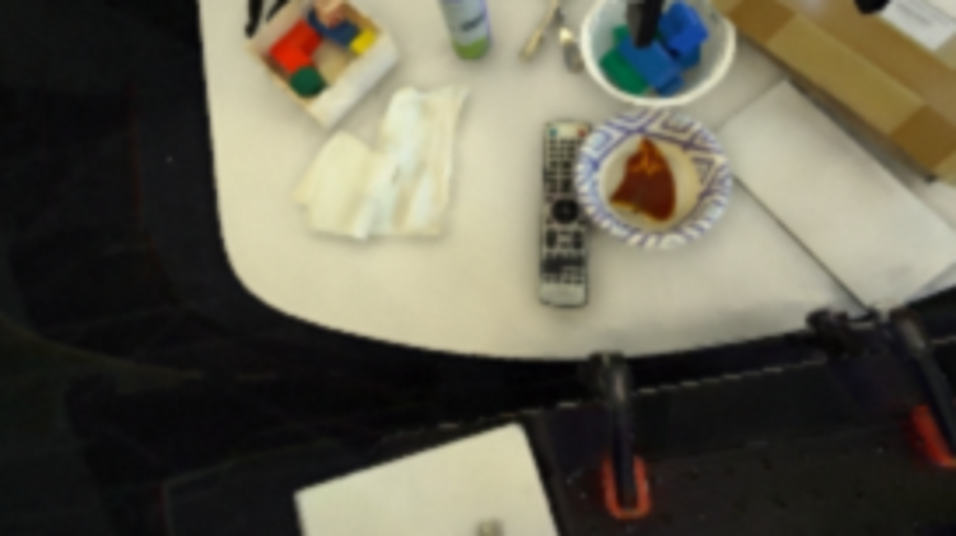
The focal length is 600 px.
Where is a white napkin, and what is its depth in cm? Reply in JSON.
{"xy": [411, 117], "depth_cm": 72.3}
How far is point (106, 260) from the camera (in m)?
1.618
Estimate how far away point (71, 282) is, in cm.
162.1
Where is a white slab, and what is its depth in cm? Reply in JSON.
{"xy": [821, 183], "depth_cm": 60.6}
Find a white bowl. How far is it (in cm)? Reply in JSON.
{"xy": [597, 33], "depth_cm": 66.9}
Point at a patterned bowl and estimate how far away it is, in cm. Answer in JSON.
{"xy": [604, 173], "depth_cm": 65.9}
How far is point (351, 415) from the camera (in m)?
1.370
